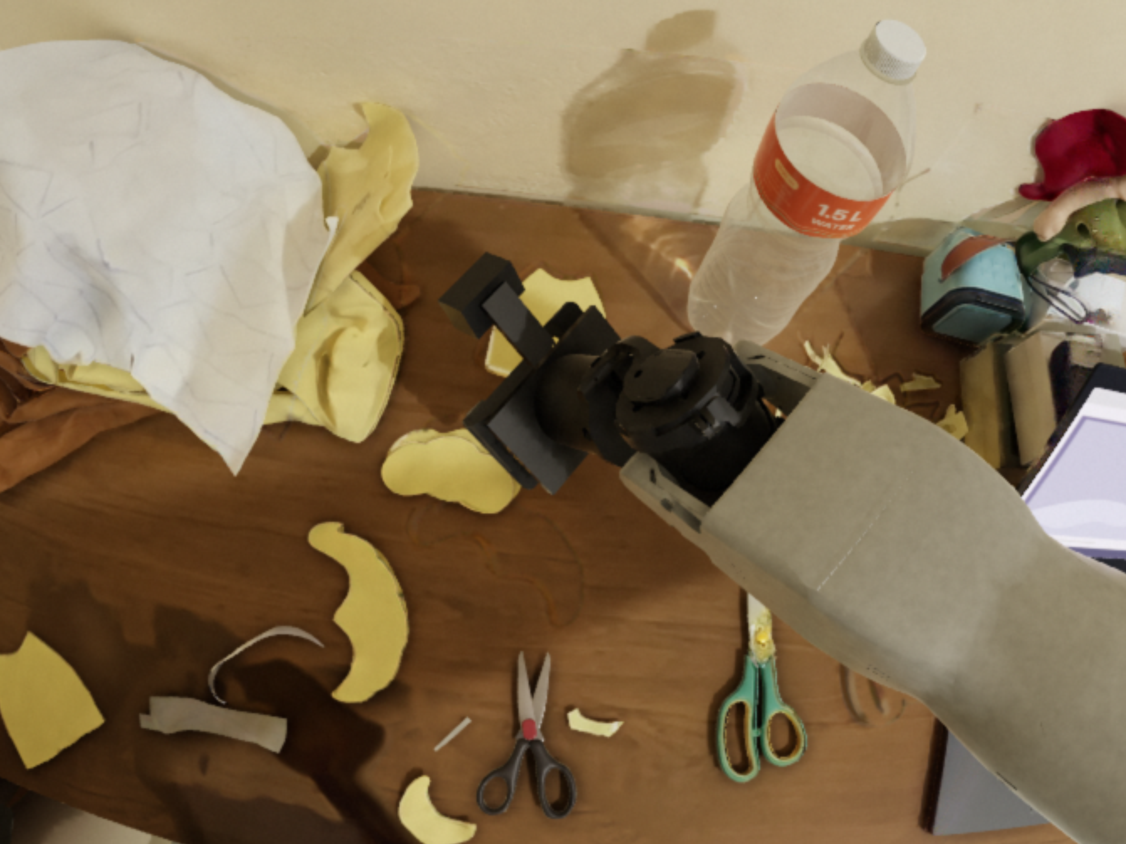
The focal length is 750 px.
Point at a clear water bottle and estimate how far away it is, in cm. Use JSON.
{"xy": [797, 212], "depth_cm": 42.4}
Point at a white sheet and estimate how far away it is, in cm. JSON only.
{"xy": [197, 291], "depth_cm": 53.8}
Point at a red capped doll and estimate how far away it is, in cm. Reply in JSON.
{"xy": [1098, 205], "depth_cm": 54.6}
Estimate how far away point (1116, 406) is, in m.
0.446
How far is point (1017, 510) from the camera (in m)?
0.250
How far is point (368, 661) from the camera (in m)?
0.506
